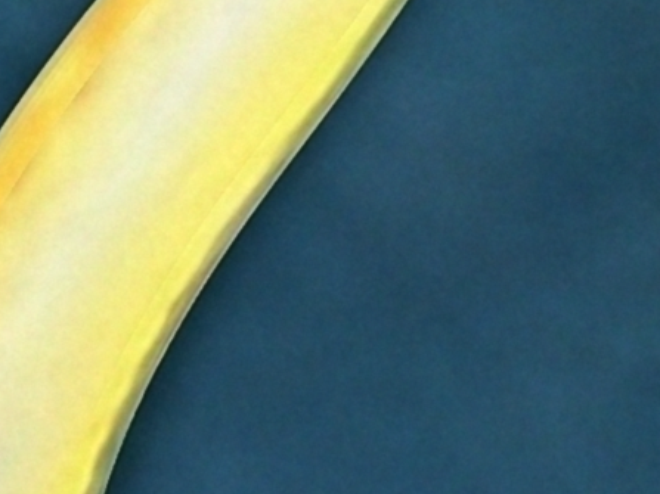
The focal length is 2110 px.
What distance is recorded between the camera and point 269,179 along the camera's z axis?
0.959 ft

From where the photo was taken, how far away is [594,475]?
0.315m

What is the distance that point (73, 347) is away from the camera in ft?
0.920

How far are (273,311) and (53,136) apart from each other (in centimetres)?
5.0

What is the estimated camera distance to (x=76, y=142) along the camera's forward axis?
0.913 ft

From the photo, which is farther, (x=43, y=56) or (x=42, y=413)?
(x=43, y=56)

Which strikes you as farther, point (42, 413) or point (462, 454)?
point (462, 454)

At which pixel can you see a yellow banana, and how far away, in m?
(0, 282), 0.279 m

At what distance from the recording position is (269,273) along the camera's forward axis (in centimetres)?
31.3

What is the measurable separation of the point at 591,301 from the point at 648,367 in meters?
0.013

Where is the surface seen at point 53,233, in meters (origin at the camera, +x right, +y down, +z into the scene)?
(-0.036, -0.002, 0.278)

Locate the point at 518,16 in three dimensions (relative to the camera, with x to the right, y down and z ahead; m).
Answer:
(0.028, -0.034, 0.311)

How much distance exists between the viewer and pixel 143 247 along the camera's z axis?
0.919 feet

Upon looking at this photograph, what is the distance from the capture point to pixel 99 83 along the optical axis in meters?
0.279

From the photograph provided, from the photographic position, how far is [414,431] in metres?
0.314

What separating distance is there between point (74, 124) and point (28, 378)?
34mm
